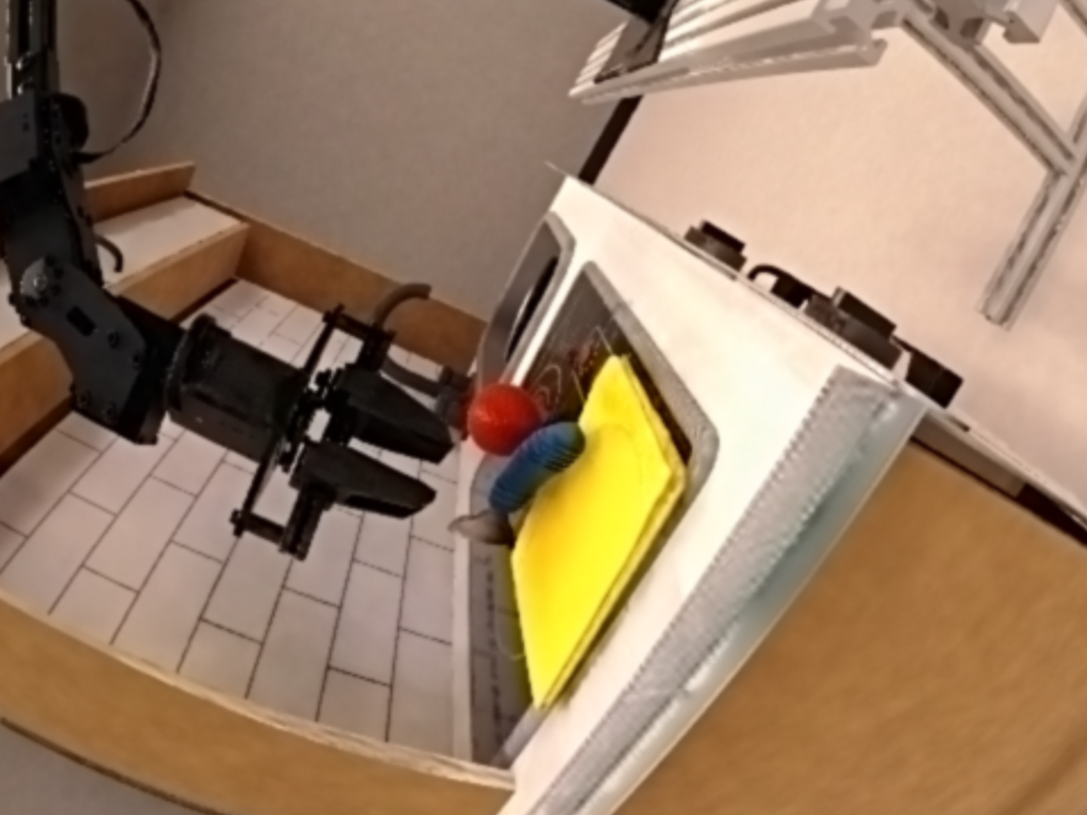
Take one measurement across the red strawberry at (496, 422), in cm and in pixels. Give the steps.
Actual size ≈ 4.0 cm
Edges: (474, 443), (528, 394)
Size in the image = √((528 − 474)² + (443 − 394)²) = 73 px
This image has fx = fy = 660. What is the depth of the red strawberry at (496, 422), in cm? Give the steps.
Distance = focal length × actual size / size in the image = 660 × 4.0 / 73 = 36.2 cm
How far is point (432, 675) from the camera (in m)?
0.349
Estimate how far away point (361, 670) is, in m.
0.323
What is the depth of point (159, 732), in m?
0.185
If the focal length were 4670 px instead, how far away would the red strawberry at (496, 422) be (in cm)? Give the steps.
Distance = focal length × actual size / size in the image = 4670 × 4.0 / 73 = 255.9 cm
